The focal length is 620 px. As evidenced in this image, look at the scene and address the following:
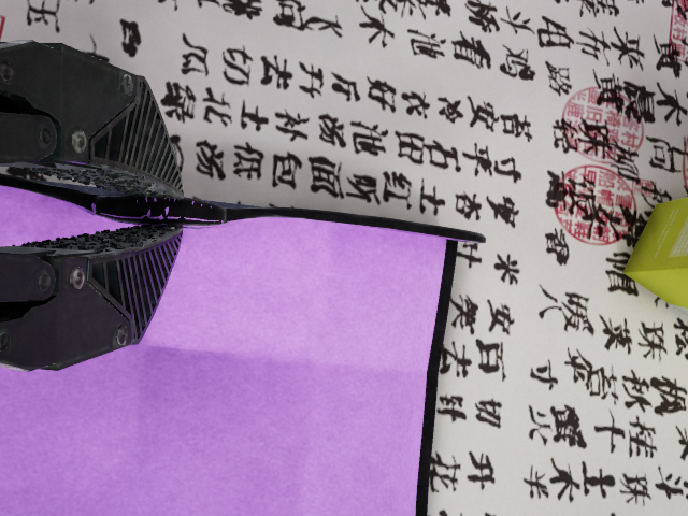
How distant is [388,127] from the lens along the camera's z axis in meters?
0.350

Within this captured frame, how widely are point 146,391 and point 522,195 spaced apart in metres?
0.233

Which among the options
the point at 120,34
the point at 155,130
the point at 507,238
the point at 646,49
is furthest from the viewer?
the point at 646,49

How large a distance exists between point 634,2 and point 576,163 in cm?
11.5

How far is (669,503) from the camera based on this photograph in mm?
361

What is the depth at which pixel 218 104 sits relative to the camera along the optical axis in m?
0.333

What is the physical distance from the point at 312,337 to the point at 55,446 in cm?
13.2

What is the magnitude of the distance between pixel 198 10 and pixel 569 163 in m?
0.229

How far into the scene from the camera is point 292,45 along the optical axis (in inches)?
13.55

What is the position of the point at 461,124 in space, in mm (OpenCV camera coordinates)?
(68, -78, 359)

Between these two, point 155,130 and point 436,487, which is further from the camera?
point 436,487

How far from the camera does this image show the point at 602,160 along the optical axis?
1.226 ft

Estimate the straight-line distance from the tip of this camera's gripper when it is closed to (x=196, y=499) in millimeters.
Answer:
166

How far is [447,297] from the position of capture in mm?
331

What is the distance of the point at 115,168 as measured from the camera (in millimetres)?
150

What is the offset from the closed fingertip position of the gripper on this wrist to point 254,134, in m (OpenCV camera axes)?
(0.012, -0.051, 0.129)

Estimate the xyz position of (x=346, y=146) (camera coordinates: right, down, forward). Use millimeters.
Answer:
(2, -62, 344)

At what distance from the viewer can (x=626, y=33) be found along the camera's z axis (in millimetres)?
385

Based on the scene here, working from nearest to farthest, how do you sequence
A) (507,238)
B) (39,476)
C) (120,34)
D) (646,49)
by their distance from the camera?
(39,476) → (120,34) → (507,238) → (646,49)

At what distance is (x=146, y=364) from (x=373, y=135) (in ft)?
0.561

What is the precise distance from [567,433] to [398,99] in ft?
0.701

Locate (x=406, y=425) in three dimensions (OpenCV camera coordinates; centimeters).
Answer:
(3.3, 8.9, 33.0)

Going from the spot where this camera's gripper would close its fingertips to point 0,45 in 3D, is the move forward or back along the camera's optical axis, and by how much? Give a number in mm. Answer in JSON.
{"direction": "back", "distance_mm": 93}

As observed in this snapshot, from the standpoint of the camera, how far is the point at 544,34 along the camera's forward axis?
37.4cm

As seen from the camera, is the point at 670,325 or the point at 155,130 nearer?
the point at 155,130

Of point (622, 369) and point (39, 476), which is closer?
point (39, 476)

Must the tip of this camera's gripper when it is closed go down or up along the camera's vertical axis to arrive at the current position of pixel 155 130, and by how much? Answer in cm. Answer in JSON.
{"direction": "up", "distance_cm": 2.0}
